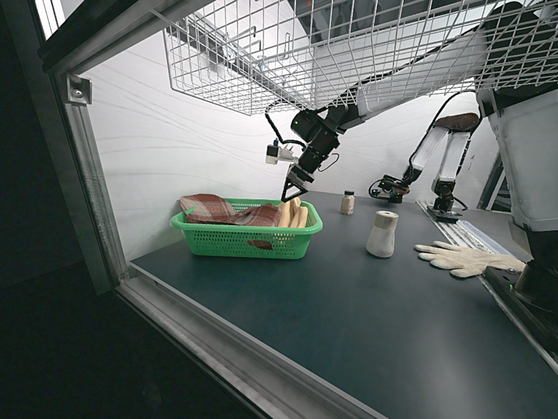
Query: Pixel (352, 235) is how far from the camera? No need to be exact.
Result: 0.59 m
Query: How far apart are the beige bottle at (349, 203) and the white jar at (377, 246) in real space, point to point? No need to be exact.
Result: 0.34 m
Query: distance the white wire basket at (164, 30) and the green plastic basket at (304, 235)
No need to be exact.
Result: 0.38 m
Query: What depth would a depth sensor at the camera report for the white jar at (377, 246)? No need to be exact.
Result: 0.46 m
